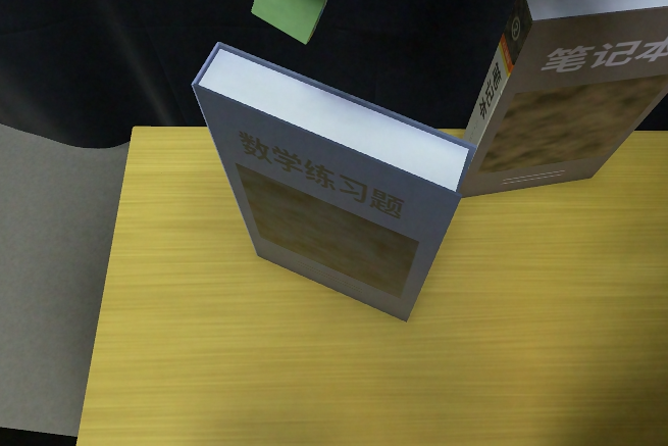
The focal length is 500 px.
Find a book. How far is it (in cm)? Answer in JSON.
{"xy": [351, 191], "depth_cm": 31.6}
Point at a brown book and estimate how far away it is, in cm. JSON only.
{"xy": [535, 108], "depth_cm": 41.9}
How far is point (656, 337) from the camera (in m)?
0.496
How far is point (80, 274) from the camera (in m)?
1.303
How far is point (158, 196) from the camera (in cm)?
54.1
